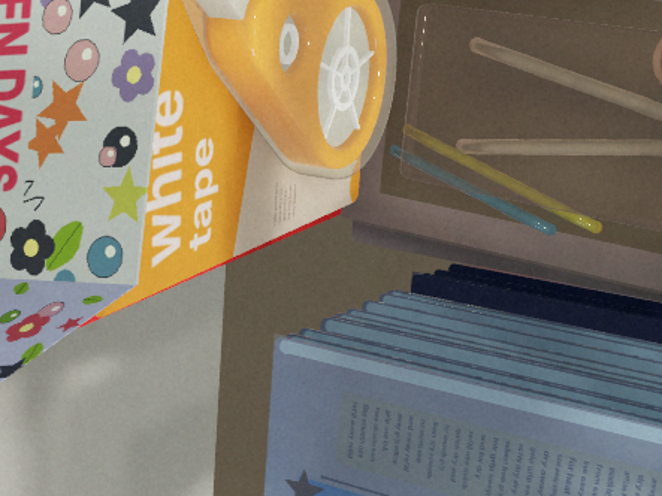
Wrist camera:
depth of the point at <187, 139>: 30 cm.
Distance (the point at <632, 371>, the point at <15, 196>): 20 cm.
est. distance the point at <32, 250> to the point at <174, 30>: 8 cm.
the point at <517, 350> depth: 36 cm.
